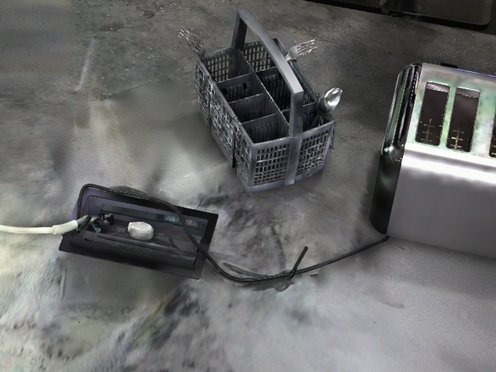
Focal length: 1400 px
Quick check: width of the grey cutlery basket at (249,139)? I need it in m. Something like 0.19 metres.
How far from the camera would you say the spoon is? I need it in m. It's 2.24 metres away.
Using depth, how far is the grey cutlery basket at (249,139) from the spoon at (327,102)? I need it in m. I get 0.15 metres.
